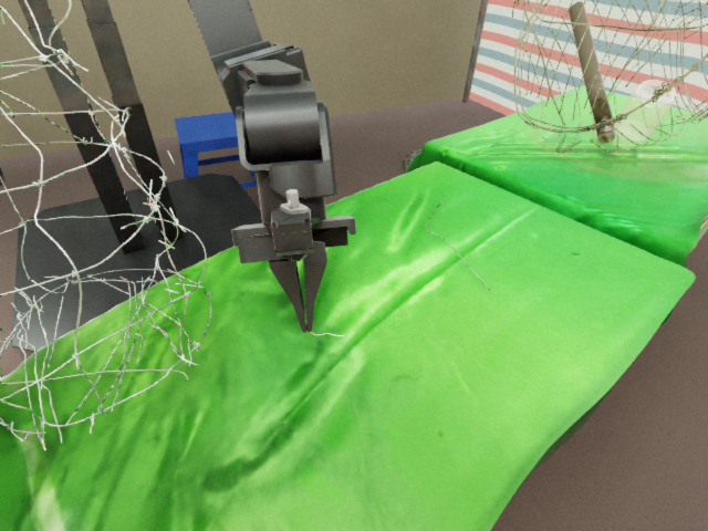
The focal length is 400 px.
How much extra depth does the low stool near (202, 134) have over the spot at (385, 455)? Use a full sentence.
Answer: The depth offset of the low stool near (202, 134) relative to the spot at (385, 455) is 1138 millimetres.
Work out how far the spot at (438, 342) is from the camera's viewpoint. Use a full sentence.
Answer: The distance between the camera and the spot at (438, 342) comes out to 397 millimetres.
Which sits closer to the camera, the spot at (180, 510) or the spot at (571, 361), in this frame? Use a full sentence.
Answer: Looking at the spot at (180, 510) and the spot at (571, 361), what sits nearer the lens is the spot at (180, 510).
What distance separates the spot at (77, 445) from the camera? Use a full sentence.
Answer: The scene depth at the spot at (77, 445) is 343 millimetres.
